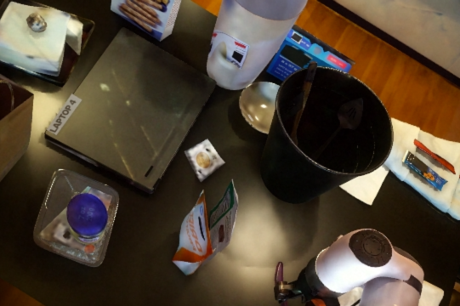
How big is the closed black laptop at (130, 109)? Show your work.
Physical size ≈ 29.3 cm
Edge pixels: (82, 81), (183, 141)
Size in the image = √((183 - 82)² + (141 - 81)²) = 117 px
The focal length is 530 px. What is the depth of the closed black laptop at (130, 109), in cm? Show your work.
Depth = focal length · physical size / size in the image = 530 · 29.3 / 117 = 132.7 cm
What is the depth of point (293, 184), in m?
1.232
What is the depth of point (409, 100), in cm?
273.0
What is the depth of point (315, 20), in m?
2.821
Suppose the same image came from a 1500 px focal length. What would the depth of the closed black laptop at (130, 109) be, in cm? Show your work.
Depth = focal length · physical size / size in the image = 1500 · 29.3 / 117 = 375.6 cm
